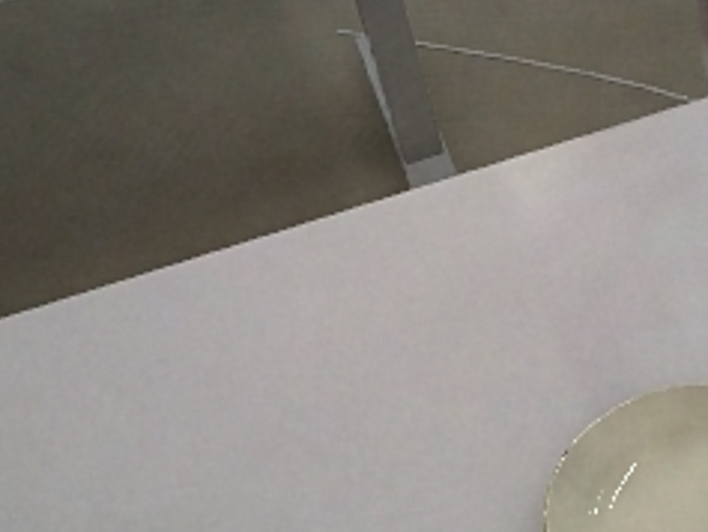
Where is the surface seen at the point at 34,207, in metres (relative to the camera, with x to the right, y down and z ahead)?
(-0.494, -0.089, 2.589)

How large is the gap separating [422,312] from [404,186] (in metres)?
1.19

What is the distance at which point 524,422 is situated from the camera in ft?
3.76

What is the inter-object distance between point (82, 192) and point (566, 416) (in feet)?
5.16

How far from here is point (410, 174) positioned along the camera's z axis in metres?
2.38

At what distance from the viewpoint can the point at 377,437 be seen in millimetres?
1169

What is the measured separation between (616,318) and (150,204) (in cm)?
143.6

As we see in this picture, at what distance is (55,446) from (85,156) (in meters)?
1.45

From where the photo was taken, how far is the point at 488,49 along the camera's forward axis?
2.60m

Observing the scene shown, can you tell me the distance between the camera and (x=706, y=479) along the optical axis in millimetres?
1064

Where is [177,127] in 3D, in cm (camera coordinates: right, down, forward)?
(-27.9, -22.3, 264.4)

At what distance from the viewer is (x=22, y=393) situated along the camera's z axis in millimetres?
1288

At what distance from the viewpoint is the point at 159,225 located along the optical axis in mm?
2490

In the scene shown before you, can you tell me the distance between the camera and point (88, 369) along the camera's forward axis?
1.29 meters
